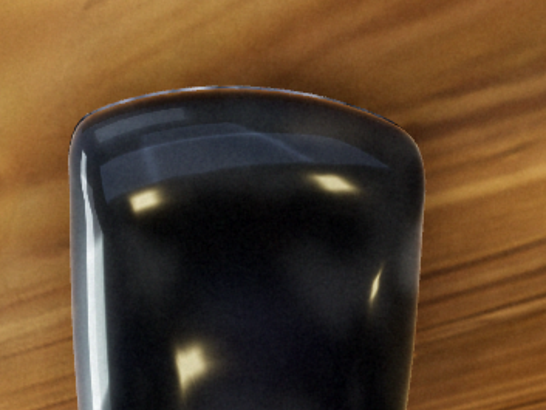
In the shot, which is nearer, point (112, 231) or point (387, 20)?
point (112, 231)

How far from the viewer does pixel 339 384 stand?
83 millimetres

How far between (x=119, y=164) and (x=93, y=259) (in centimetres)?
1.6

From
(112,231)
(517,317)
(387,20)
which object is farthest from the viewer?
(517,317)

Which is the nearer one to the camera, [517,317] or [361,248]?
[361,248]

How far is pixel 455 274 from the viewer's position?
0.114 m

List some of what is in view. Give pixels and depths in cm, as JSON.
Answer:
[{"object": "black glasses case", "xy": [257, 239], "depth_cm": 7.4}]

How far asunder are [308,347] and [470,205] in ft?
0.165

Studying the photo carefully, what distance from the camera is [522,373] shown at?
126 mm

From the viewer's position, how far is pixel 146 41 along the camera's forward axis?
90 millimetres

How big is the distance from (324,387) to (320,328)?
1.1cm

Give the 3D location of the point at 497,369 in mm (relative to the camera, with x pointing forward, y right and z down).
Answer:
(125, 53, 40)

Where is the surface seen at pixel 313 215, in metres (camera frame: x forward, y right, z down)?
(0.075, 0.005, 0.002)

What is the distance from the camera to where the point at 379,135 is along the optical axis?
78mm

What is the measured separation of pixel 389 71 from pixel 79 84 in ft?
0.188

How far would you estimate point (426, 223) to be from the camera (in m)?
0.109

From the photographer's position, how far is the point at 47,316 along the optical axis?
0.106m

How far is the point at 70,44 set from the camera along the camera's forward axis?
0.088 m
